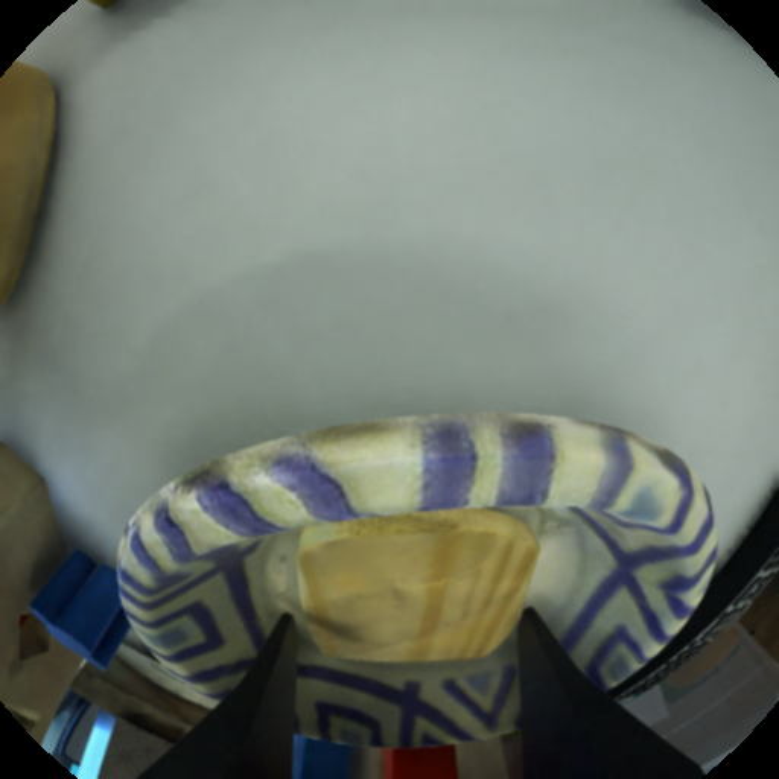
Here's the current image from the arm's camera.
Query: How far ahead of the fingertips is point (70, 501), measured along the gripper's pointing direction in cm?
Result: The along-axis distance from the fingertips to point (70, 501) works out to 0.9 cm.
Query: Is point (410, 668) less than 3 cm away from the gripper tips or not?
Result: no
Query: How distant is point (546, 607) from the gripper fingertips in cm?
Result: The gap between the jaw tips and point (546, 607) is about 4.9 cm.
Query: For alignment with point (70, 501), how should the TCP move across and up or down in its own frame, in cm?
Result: To center point (70, 501) on the tool axis, the gripper moves 13.1 cm to the left and 2.7 cm up.
